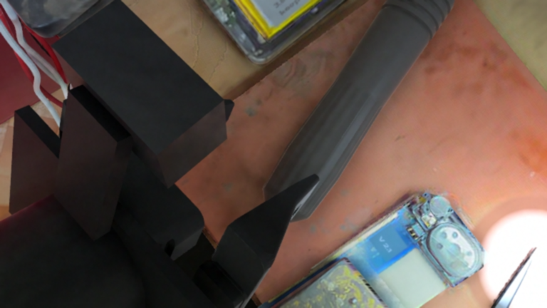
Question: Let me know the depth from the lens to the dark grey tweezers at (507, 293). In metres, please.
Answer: 0.34

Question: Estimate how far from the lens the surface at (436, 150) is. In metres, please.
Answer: 0.35

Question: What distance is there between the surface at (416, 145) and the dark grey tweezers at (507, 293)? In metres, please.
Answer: 0.09

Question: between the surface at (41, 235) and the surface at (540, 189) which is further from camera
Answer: surface at (540, 189)

